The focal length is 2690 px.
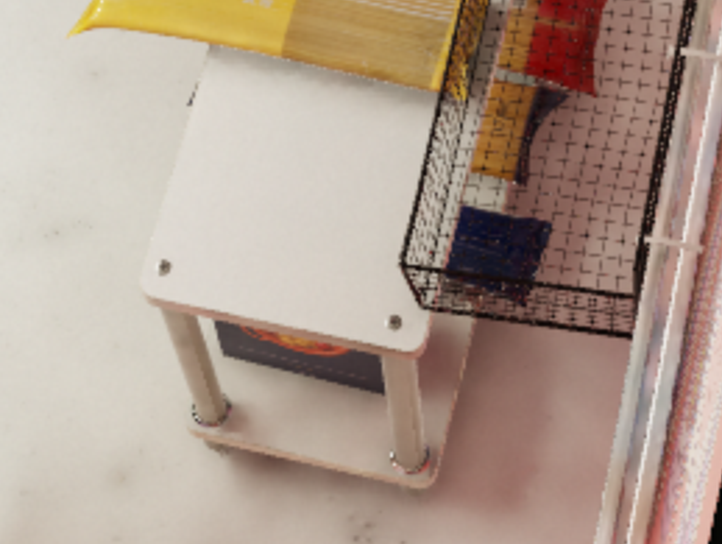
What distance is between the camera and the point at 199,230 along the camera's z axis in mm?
1810

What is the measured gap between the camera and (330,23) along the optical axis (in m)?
1.832

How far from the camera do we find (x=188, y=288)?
179.4cm

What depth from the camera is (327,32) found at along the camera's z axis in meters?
1.830

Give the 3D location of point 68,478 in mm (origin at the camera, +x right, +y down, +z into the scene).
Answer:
(-230, 162, 2115)

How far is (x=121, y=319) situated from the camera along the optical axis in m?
2.164

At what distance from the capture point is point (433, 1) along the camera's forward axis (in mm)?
1841

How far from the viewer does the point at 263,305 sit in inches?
70.35

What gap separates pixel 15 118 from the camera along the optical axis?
2.236 m

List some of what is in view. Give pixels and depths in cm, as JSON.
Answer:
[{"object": "yellow pasta bag", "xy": [352, 43], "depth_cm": 182.6}]
